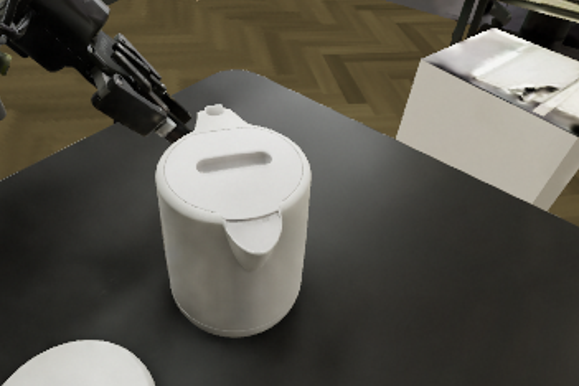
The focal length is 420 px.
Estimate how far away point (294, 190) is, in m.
0.312
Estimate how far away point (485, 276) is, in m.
0.460
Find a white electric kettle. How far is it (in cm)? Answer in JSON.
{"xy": [202, 182], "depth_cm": 31.0}
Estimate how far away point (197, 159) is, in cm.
32.9
